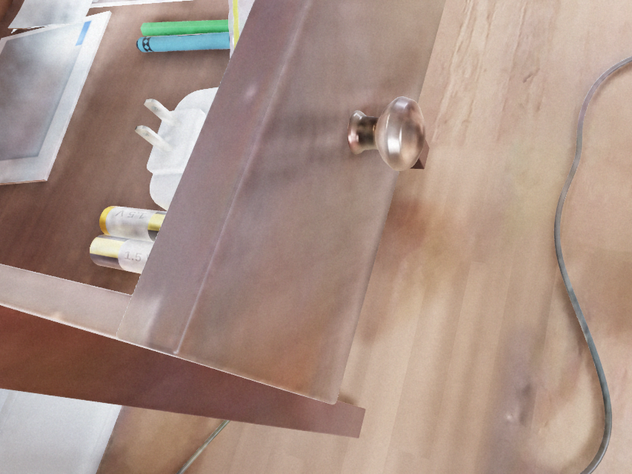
The distance between the lens and the grey picture card at 50,70 is 32.7 cm.
The distance between the lens and the spot at pixel 316,352 is 18.3 cm.
The distance between the lens and the spot at pixel 291,249 is 16.0 cm.
The distance between the lens and the spot at pixel 269,112 is 14.1 cm.
The distance between the lens and the spot at pixel 241,338 is 14.3 cm.
The distance between the lens and the spot at pixel 370,208 is 20.9 cm.
The spot at pixel 537,202 lies at roughly 74.0 cm from the camera.
